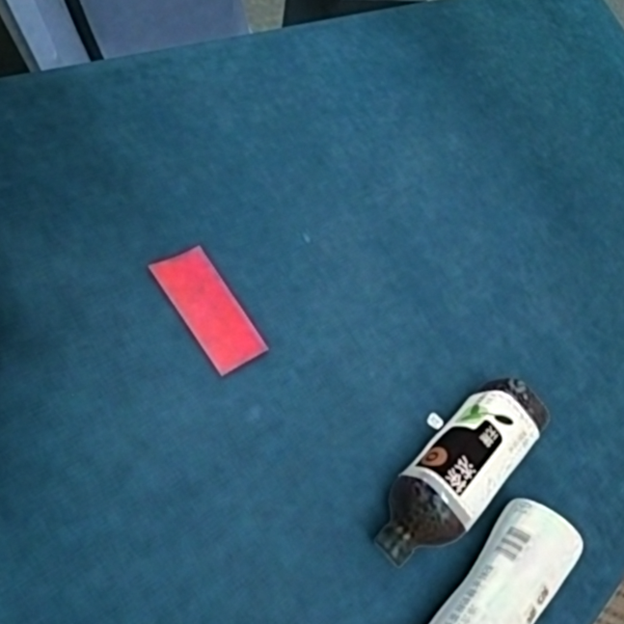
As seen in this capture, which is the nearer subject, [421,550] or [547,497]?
[421,550]

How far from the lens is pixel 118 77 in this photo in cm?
38.0

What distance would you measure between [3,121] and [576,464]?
629mm

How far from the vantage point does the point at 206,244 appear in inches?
13.26

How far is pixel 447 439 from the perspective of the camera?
10.75 inches

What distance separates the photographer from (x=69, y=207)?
322 millimetres

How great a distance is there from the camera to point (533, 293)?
1.337ft

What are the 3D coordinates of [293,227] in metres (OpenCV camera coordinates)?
(-0.013, -0.075, 0.364)

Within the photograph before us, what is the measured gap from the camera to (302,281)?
344 mm

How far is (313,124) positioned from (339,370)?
27.3 cm

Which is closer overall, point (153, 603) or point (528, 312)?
point (153, 603)

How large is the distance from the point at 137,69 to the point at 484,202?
392 millimetres

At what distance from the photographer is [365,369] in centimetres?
32.4

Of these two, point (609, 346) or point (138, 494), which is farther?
point (609, 346)

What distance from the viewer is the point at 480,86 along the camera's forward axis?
1.690 ft

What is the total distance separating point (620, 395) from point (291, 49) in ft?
1.845

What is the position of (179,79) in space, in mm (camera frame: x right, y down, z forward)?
(-122, -216, 397)
